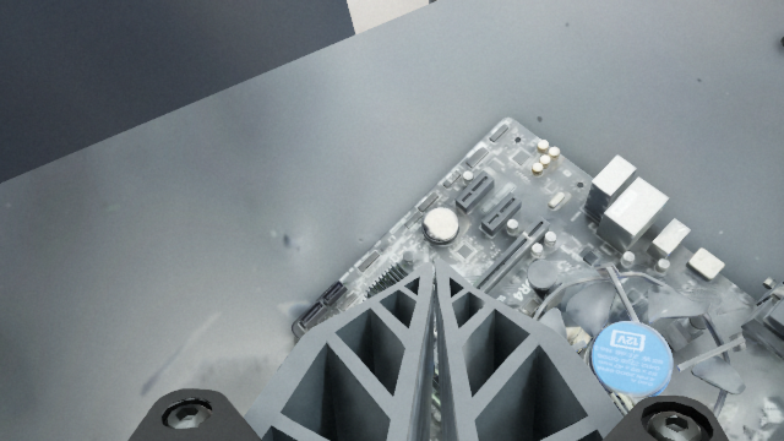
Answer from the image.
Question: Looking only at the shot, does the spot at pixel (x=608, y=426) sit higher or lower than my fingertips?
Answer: lower

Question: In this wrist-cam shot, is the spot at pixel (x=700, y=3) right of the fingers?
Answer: yes

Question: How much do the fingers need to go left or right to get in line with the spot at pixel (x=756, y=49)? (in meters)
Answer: right 0.205 m

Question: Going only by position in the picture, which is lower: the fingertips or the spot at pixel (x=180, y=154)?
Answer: the fingertips

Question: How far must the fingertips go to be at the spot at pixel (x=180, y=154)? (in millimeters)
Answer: 344 mm

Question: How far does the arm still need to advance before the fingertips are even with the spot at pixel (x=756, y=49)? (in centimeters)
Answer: 31.9 cm

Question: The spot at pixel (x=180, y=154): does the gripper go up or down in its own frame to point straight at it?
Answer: down

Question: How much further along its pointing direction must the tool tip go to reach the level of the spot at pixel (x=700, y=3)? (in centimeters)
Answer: 35.0 cm

